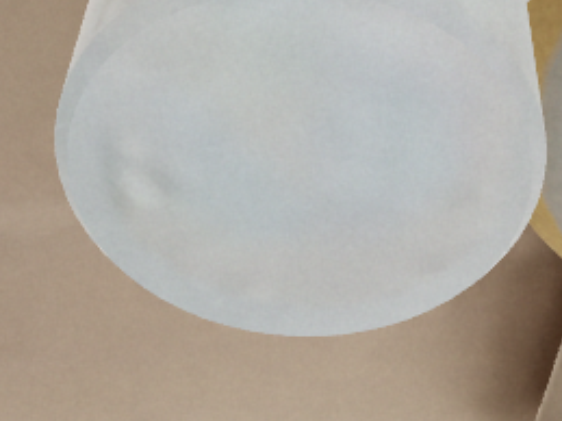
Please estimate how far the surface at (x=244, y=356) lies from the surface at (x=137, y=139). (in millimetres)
Approximately 251 mm.

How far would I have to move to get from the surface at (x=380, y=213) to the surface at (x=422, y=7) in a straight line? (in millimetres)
Approximately 19 mm.

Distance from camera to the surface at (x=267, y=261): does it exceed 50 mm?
Yes.

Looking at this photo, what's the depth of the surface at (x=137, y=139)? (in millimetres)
Approximately 99 mm.

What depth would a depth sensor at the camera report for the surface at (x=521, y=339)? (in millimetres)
Approximately 333 mm.

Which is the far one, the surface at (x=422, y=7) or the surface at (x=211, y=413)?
The surface at (x=211, y=413).

